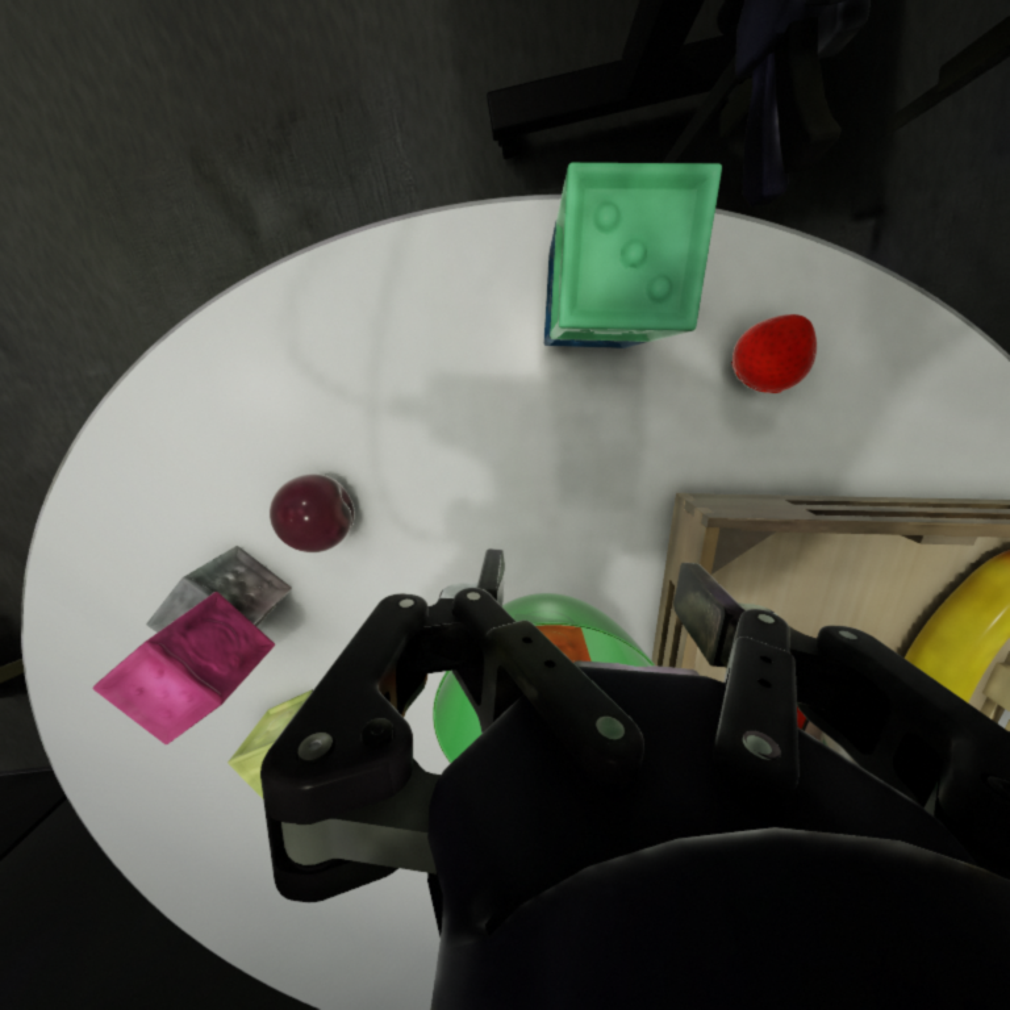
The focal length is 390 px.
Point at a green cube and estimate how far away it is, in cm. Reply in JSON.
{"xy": [660, 220], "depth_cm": 14.4}
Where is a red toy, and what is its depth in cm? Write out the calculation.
Position in the image: (766, 362)
Endpoints: (773, 317), (773, 393)
Span in the image = 393 - 317 = 76 px
True span ≈ 4.1 cm
Depth = focal length · true span / span in the image = 390 · 4.1 / 76 = 21.0 cm
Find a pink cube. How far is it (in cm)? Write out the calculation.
Position in the image: (162, 684)
Endpoints: (155, 633), (218, 707)
Span in the image = √((218 - 155)² + (707 - 633)²) = 97 px
True span ≈ 5.4 cm
Depth = focal length · true span / span in the image = 390 · 5.4 / 97 = 21.7 cm
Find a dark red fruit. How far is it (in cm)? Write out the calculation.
Position in the image: (321, 508)
Endpoints: (282, 484), (340, 541)
Span in the image = √((340 - 282)² + (541 - 484)²) = 81 px
True span ≈ 5.3 cm
Depth = focal length · true span / span in the image = 390 · 5.3 / 81 = 25.5 cm
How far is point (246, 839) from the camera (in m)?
0.424
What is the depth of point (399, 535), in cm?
30.3
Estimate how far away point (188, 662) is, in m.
0.225
